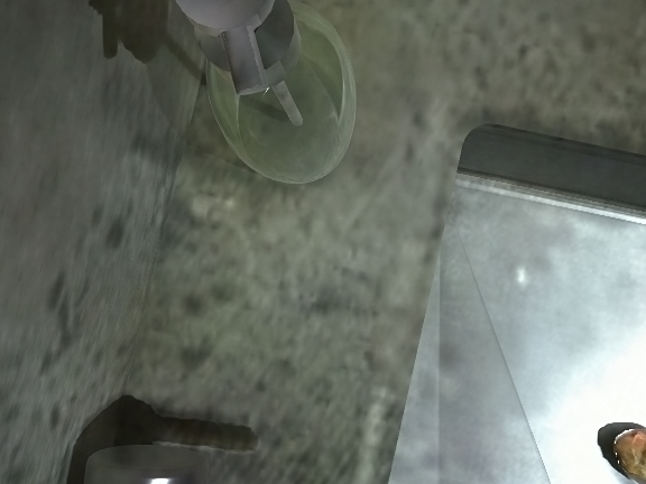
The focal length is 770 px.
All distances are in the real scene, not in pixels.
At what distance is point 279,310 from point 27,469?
131 millimetres

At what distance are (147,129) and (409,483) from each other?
0.306m

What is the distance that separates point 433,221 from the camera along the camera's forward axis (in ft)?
1.167

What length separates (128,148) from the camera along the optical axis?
29.1 cm

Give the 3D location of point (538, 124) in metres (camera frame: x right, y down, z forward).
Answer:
(0.100, -0.054, 0.355)

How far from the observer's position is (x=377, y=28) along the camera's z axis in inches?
14.22

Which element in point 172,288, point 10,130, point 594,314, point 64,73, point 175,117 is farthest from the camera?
point 594,314

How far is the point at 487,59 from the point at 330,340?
149mm

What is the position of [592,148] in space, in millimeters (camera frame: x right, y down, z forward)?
(126, -44, 358)

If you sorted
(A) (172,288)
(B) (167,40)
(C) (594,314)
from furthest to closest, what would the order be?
1. (C) (594,314)
2. (A) (172,288)
3. (B) (167,40)

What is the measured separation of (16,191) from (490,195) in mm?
348

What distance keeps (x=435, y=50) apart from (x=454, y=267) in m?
0.181

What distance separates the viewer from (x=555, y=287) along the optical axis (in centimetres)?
49.8

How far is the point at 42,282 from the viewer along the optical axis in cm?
24.3

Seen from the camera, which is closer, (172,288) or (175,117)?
(175,117)

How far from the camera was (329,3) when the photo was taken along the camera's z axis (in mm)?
363

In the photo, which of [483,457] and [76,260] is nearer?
[76,260]

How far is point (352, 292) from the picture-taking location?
35.6 cm

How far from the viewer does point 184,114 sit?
13.86 inches

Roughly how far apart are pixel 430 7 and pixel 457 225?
178 millimetres

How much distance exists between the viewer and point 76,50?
0.230 metres

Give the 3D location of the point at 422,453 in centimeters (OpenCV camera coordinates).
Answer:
(6.5, 13.7, 50.1)

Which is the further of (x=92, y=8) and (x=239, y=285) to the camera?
(x=239, y=285)
